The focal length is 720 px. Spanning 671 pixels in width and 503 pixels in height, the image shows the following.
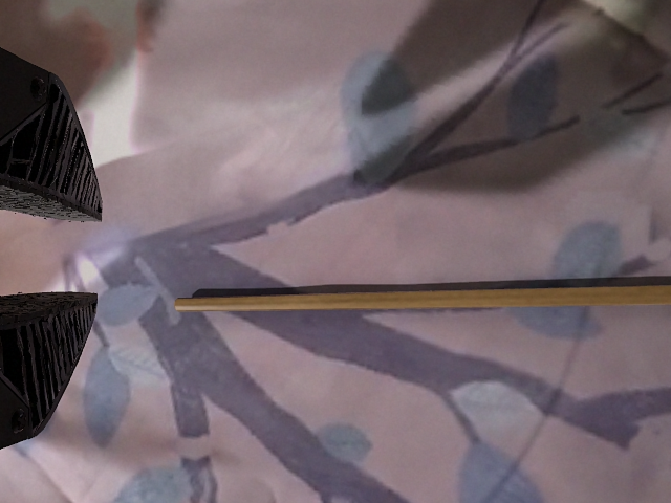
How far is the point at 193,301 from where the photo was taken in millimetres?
257

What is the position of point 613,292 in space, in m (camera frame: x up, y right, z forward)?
(-0.013, 0.084, 0.217)

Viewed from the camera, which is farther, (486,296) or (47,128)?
(486,296)

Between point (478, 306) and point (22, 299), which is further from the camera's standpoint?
point (478, 306)

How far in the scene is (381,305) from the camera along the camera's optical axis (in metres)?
0.24

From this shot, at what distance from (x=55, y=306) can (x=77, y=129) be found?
1.62 inches

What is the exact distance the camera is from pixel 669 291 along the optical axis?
212 millimetres

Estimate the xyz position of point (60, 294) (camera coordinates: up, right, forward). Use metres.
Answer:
(-0.011, -0.072, 0.187)

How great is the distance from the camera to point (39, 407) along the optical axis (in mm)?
152

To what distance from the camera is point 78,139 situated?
16.8 cm

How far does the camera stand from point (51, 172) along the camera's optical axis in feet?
0.51

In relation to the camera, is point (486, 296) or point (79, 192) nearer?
point (79, 192)

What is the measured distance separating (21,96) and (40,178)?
0.059 ft

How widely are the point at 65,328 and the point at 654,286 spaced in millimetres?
165

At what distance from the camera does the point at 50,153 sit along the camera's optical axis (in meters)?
0.15

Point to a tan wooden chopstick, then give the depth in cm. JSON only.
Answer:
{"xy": [571, 294], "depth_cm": 22.0}

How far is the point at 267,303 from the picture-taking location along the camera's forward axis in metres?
0.25
